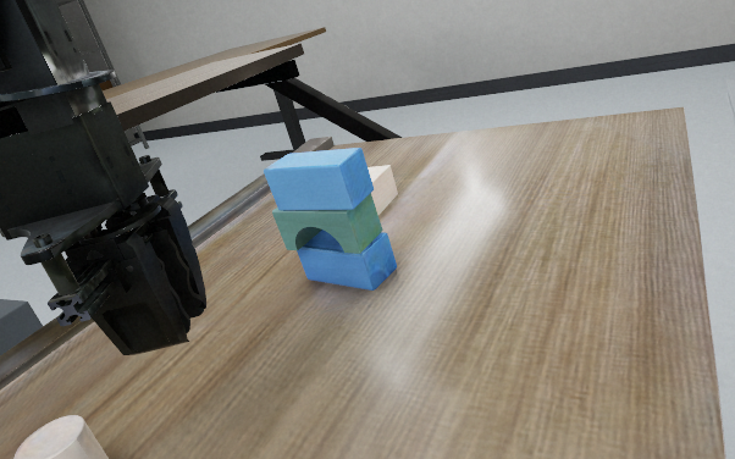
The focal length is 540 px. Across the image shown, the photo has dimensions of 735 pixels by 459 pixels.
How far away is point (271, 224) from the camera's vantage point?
1.658 feet

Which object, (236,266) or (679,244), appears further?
(236,266)

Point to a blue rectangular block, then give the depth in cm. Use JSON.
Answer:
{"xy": [327, 189], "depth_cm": 32.1}

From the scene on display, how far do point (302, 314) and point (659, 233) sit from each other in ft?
0.747

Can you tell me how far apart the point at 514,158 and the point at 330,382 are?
0.303m

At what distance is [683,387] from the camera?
214mm

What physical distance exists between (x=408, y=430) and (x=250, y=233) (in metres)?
0.300

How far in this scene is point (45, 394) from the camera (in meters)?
0.344

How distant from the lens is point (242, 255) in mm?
457

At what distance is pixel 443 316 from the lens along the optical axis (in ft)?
0.994

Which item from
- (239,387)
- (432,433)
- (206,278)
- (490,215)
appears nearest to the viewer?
(432,433)

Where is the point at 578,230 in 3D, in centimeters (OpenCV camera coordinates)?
(14.0, 0.0, 34.8)

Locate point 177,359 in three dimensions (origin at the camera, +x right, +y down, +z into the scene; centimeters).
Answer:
(-11.6, 8.0, 33.9)

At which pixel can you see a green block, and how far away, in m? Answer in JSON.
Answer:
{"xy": [360, 234], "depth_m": 0.335}

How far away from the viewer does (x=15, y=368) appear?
1.226 ft

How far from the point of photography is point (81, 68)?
0.207m

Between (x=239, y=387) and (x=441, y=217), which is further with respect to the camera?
(x=441, y=217)

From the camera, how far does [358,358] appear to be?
11.46 inches

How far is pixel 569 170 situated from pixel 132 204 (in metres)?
0.343
